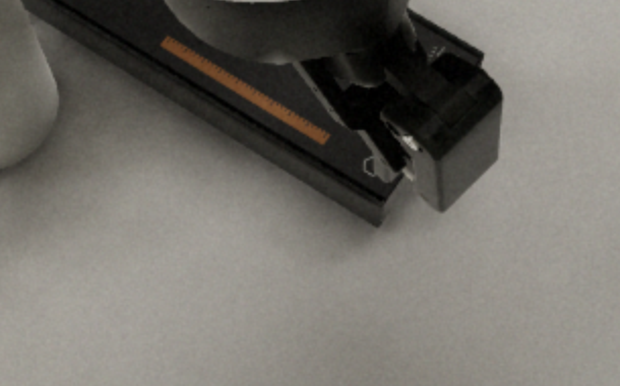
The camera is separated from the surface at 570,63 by 49.7cm.
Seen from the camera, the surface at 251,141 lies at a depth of 46.7cm.
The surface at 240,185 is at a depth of 47.6cm.
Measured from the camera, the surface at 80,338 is 45.2cm away.
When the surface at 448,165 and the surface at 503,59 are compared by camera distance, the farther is the surface at 503,59.
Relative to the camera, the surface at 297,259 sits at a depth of 46.4cm.
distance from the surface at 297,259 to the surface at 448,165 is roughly 20.9cm
